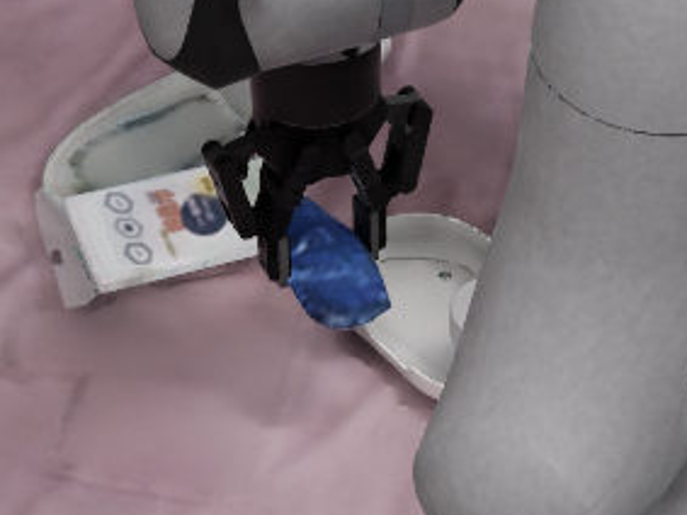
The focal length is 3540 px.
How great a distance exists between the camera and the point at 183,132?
226.7 centimetres

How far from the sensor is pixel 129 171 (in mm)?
2239

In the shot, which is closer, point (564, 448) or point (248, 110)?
point (564, 448)

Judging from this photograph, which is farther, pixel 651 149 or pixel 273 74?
pixel 273 74

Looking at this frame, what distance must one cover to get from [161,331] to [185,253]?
0.059m

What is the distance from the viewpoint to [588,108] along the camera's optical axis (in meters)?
1.485

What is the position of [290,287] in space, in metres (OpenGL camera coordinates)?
(-0.033, -0.019, -2.174)

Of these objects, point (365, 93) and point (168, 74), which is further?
point (168, 74)

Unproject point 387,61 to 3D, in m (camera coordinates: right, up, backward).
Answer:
(0.029, 0.129, -2.334)

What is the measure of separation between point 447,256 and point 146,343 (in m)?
0.198

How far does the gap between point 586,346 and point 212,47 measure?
1.099ft

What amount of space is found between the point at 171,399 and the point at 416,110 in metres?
0.232

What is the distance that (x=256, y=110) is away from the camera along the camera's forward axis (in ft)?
6.574

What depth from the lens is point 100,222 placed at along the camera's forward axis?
218.8cm

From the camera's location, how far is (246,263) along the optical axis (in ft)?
7.188

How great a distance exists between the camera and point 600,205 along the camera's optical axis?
4.969 ft

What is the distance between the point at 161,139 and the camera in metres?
2.261

